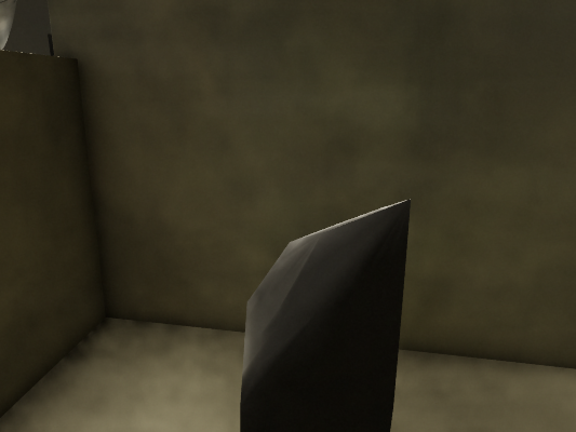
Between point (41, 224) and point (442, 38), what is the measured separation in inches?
9.02

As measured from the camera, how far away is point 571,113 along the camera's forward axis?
8.42 inches

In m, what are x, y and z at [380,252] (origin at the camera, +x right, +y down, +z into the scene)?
(0.023, 0.009, 0.102)

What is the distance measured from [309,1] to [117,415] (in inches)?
9.06

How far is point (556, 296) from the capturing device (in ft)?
0.794

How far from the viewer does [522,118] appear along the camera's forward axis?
21.7cm

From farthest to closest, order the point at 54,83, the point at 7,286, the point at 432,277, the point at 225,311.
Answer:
the point at 225,311 > the point at 432,277 > the point at 54,83 > the point at 7,286

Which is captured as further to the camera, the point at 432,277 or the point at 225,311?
the point at 225,311

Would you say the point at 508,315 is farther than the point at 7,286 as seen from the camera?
Yes

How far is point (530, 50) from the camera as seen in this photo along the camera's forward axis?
0.682 ft

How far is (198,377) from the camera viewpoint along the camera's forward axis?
0.231 m

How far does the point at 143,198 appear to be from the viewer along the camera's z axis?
257 millimetres

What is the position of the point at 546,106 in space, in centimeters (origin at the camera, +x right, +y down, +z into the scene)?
(13.0, -5.5, 21.4)

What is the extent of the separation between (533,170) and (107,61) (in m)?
0.243

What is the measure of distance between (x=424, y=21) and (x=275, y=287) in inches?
6.31

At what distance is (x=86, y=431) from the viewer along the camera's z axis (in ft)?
0.629

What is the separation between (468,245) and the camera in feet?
0.787

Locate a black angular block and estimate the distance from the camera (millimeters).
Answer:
[296,339], 107 millimeters
